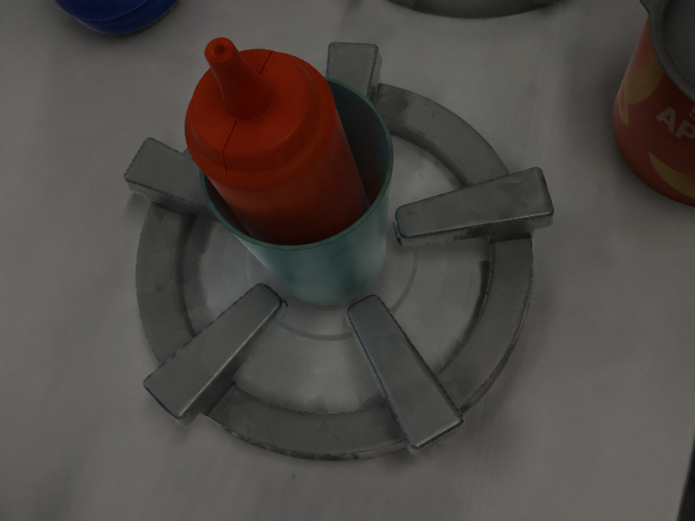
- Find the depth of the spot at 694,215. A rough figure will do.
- approx. 27 cm
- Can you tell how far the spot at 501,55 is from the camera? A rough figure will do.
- approx. 30 cm
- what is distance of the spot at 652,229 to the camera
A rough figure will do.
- approx. 27 cm
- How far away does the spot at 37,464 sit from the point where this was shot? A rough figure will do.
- approx. 27 cm
